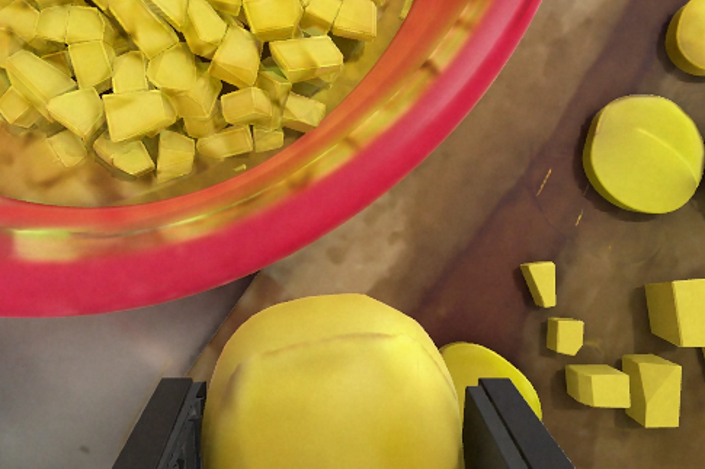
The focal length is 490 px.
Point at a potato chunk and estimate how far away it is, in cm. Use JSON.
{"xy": [659, 400], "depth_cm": 21.3}
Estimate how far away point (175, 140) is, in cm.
21.1
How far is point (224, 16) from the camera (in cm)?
20.3
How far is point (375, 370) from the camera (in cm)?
8.3
